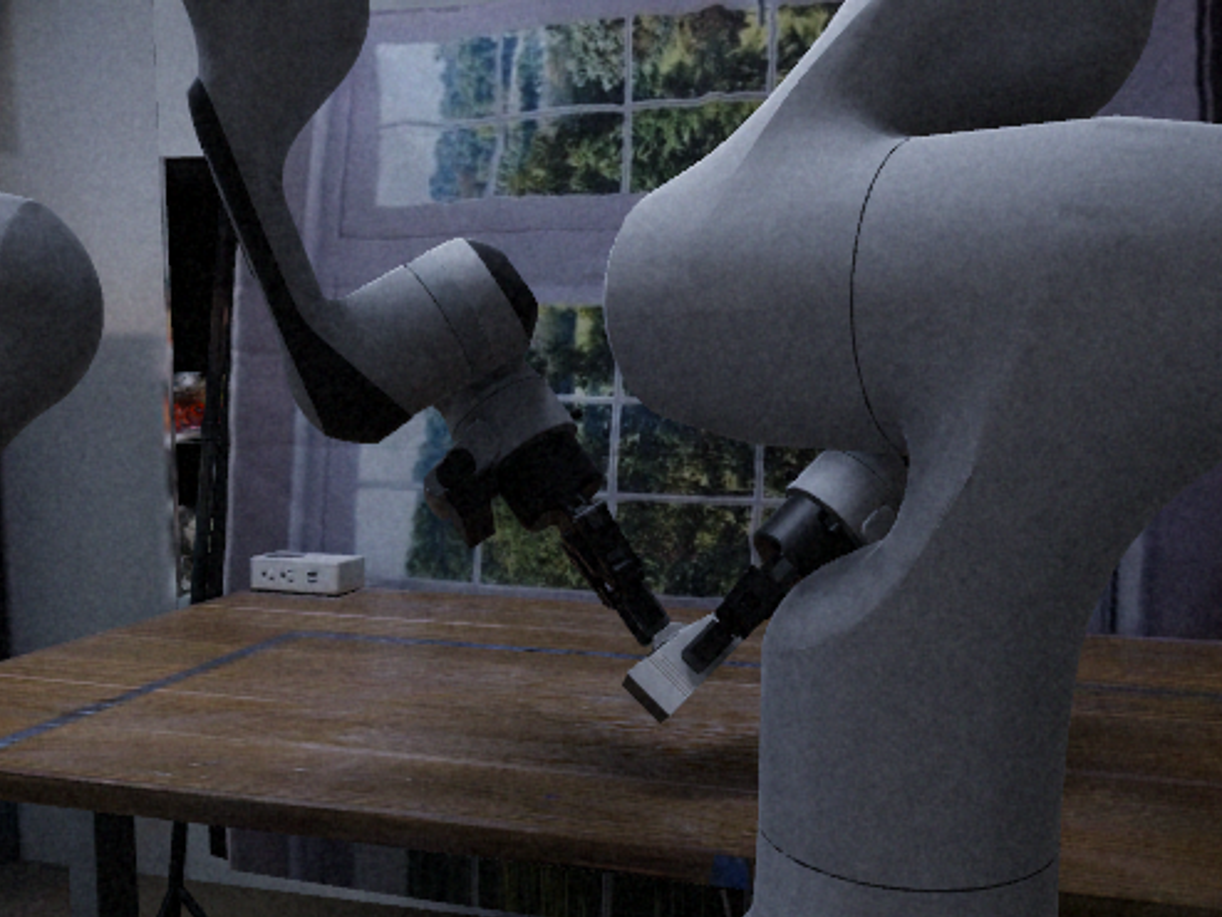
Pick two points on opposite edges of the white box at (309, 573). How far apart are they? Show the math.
Actual size ≈ 15.3 cm
Opposite edges: (250, 570), (364, 577)
Size in the image = √((364 - 250)² + (577 - 570)²) = 114 px
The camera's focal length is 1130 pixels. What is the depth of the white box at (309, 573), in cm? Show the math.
Depth = focal length × actual size / size in the image = 1130 × 15.3 / 114 = 151.7 cm
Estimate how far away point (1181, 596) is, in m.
1.376
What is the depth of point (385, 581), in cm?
163.2
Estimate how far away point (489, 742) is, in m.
0.963
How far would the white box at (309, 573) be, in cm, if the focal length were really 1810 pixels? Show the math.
Depth = focal length × actual size / size in the image = 1810 × 15.3 / 114 = 242.9 cm
